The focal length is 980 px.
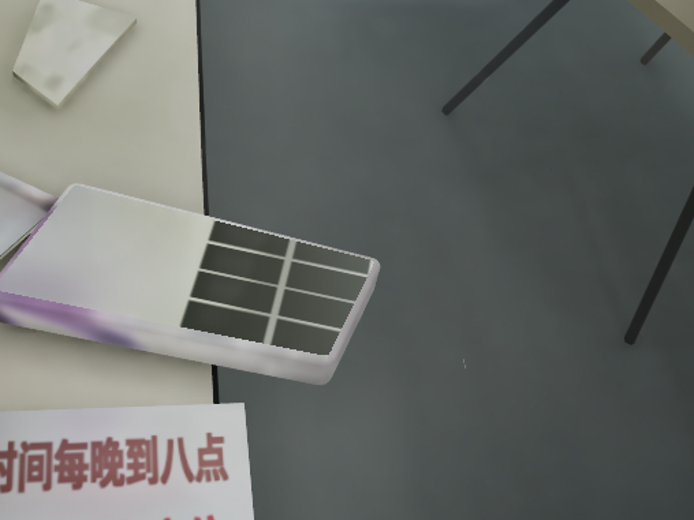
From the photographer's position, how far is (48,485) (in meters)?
0.35

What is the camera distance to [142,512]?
354 millimetres

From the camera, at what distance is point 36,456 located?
361 millimetres

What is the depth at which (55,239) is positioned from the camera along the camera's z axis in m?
0.40

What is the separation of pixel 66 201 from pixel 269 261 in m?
0.09

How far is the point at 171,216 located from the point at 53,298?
0.200 feet

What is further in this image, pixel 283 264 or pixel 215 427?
pixel 283 264

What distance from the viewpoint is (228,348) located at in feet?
1.26

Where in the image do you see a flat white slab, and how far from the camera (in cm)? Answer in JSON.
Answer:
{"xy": [66, 38], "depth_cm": 49.4}

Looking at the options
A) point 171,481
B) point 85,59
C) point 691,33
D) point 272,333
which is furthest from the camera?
point 691,33

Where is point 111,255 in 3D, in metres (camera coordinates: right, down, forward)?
(-0.095, -0.002, 0.398)

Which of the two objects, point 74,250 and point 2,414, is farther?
point 74,250

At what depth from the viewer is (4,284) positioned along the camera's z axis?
383mm

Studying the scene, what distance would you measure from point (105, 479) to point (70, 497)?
1.3 centimetres

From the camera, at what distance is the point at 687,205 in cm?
123.1

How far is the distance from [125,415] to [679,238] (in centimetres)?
102.6

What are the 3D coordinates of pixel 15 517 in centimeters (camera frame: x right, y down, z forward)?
(-11.5, 9.0, 34.7)

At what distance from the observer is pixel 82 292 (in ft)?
1.26
